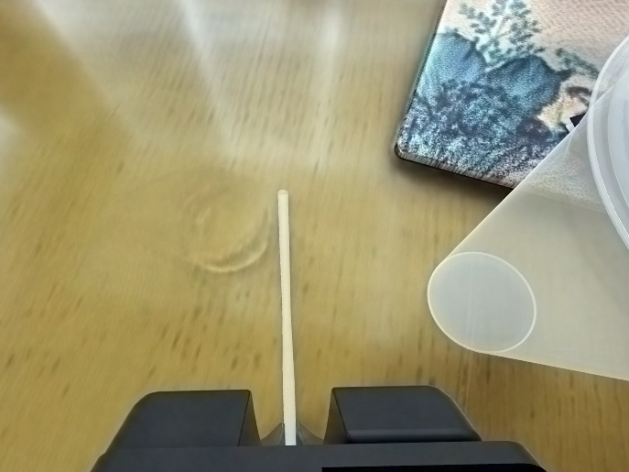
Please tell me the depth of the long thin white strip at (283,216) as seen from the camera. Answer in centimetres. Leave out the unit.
18.0

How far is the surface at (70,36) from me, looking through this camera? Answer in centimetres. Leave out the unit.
24.6

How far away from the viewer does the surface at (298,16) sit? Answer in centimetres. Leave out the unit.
26.5

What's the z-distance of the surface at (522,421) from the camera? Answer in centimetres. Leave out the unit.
14.9

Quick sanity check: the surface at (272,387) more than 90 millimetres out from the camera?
Yes

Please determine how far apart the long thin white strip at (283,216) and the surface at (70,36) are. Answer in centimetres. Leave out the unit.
26.3

